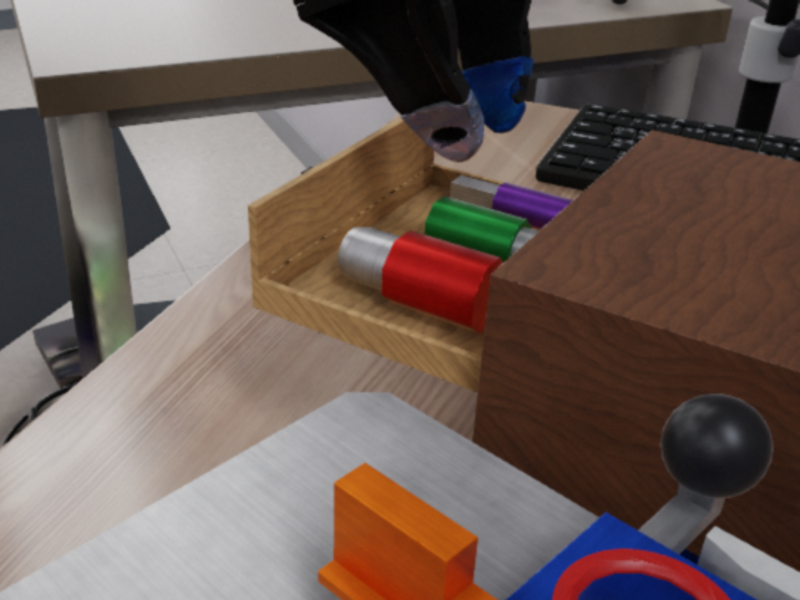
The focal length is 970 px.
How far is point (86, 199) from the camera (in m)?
0.899
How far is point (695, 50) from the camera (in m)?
1.031
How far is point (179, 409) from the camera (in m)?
0.462
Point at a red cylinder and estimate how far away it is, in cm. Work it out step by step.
Location: (442, 294)
Endpoints: (406, 307), (428, 235)
Size in pixels = √((428 − 406)² + (307 − 235)²) = 75 px
Real size ≈ 2.9 cm
Depth = focal length × real size ÷ size in pixels = 970 × 2.9 ÷ 75 = 37.5 cm
